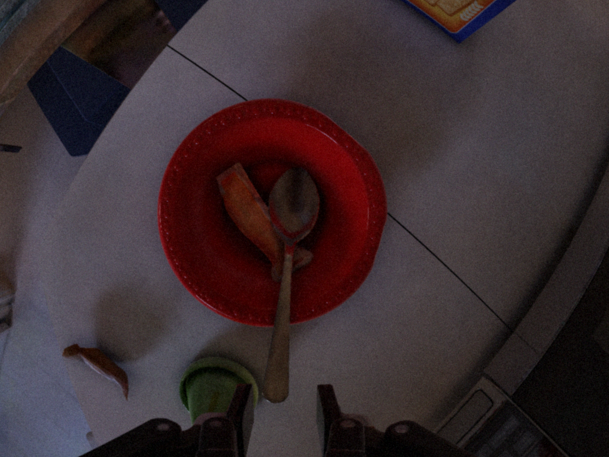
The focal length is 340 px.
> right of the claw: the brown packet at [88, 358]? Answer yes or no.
No
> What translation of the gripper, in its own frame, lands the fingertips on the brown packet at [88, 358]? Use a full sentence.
The TCP reaches the brown packet at [88, 358] after a tool-frame translation of 17.2 centimetres left, 2.6 centimetres down and 9.7 centimetres forward.
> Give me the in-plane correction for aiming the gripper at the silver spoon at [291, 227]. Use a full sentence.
In the plane at right angles to the fingers, the tool must move to align with the silver spoon by 0.3 centimetres right and 8.7 centimetres up.
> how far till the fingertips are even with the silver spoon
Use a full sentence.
The along-axis distance from the fingertips to the silver spoon works out to 10.3 centimetres.
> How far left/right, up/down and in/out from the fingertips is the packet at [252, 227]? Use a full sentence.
For the tool tip to get to the packet at [252, 227], move it 2.4 centimetres left, 8.6 centimetres up and 9.3 centimetres forward.
